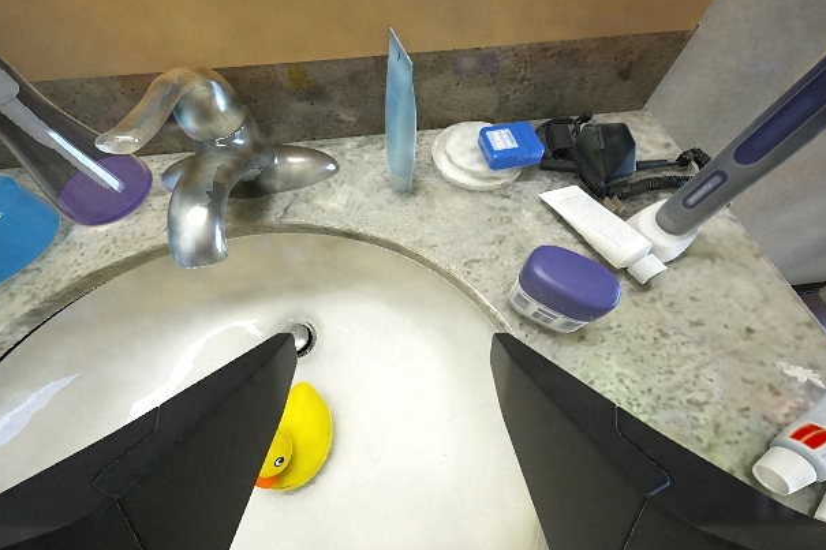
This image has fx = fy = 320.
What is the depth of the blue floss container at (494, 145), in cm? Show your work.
Actual span ≈ 5.3 cm
Edges: (480, 150), (540, 141)
Span in the image = √((540 - 480)² + (150 - 141)²) = 61 px
Depth = focal length · actual span / span in the image = 320 · 5.3 / 61 = 27.8 cm
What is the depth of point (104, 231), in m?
0.284
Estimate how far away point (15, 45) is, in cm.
23.7
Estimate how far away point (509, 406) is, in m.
0.076
